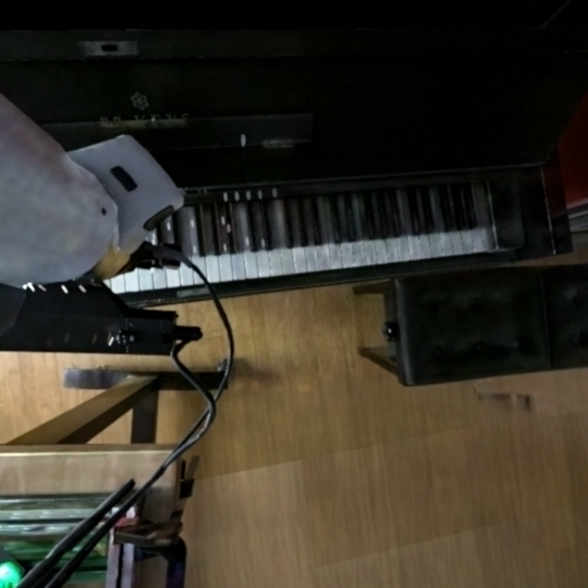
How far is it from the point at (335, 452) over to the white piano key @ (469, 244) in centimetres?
112.3 centimetres
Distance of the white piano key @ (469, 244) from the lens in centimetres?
57.4 centimetres
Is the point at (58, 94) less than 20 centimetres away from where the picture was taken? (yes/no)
No
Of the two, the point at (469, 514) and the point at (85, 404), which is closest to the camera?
The point at (85, 404)
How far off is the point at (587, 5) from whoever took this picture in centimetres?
35.9 centimetres
